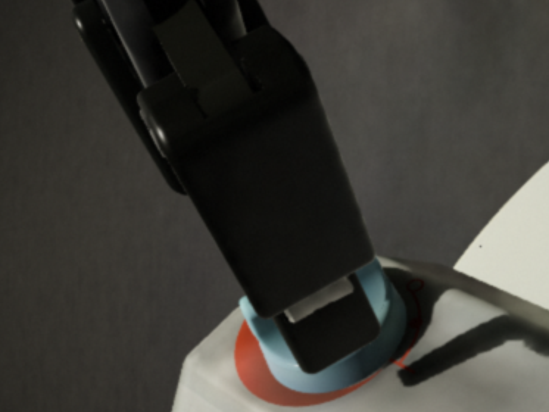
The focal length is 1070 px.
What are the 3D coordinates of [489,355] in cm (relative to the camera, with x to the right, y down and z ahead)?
(5.4, 3.8, 26.7)

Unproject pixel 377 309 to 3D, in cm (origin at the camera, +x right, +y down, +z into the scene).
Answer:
(2.7, 2.7, 28.0)

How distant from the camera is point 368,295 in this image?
28.2 centimetres

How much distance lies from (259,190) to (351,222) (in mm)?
24

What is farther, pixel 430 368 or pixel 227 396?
pixel 227 396

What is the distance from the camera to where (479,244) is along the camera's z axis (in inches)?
27.18

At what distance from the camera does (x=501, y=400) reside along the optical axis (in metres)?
0.255

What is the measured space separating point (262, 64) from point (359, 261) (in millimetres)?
53

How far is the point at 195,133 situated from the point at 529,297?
52.0 centimetres

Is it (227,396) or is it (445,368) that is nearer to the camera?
(445,368)

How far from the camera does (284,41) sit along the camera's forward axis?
0.578 ft

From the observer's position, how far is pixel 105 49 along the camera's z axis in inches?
8.39

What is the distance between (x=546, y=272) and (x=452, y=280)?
36.8 centimetres

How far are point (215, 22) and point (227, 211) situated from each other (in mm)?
35

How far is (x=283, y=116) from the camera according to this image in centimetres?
17.4

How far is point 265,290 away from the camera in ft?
0.671

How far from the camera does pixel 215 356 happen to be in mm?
306

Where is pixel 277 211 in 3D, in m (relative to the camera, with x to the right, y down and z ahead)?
(0.001, 0.001, 0.190)

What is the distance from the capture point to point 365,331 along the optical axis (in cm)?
25.7
